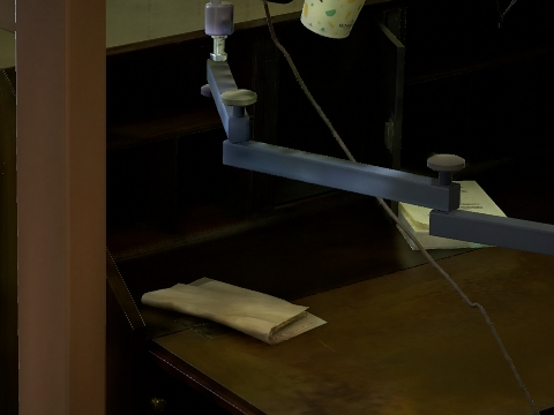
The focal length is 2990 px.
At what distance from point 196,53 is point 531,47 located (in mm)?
513

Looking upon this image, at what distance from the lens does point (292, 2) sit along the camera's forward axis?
3632 millimetres

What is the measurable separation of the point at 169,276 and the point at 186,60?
0.348 m

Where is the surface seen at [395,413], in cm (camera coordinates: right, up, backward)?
(12.4, -21.7, -314.7)

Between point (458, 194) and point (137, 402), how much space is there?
672mm

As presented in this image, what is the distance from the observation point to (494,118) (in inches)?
157.05

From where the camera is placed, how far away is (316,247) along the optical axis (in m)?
3.547

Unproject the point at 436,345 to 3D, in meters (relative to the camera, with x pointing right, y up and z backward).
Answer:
(0.177, -0.152, -3.307)

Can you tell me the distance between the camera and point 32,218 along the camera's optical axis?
7.818 ft

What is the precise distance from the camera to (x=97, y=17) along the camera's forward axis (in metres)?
2.316

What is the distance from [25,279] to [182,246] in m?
1.134

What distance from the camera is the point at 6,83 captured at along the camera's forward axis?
130.32 inches

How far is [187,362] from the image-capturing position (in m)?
3.197

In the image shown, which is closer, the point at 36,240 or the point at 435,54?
the point at 36,240

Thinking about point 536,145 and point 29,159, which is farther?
point 536,145

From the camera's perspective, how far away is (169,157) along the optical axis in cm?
353.4

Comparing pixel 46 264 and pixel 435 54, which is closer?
pixel 46 264
